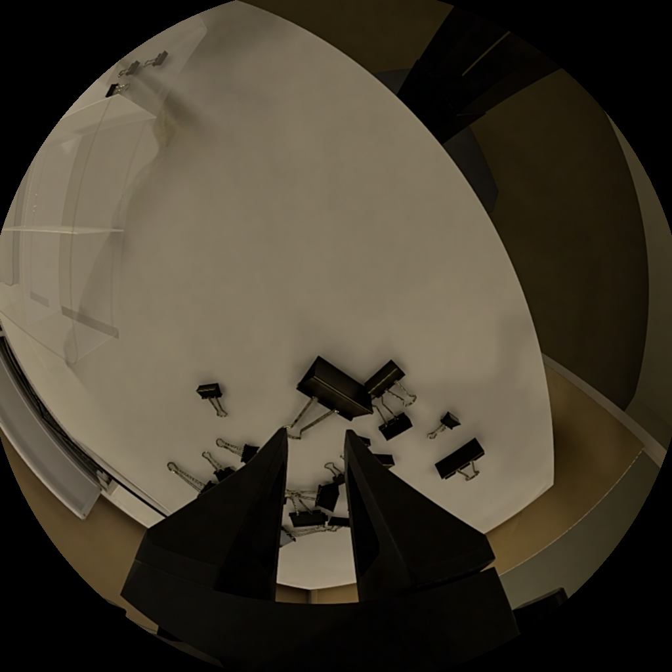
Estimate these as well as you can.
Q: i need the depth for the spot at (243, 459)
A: 20.0 cm
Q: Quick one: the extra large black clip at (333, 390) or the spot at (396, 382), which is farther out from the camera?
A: the spot at (396, 382)
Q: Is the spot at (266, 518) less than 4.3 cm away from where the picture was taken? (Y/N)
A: N
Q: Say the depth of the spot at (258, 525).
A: 6.8 cm
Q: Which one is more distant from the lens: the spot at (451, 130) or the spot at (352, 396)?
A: the spot at (451, 130)
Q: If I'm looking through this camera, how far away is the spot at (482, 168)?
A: 57.7 cm
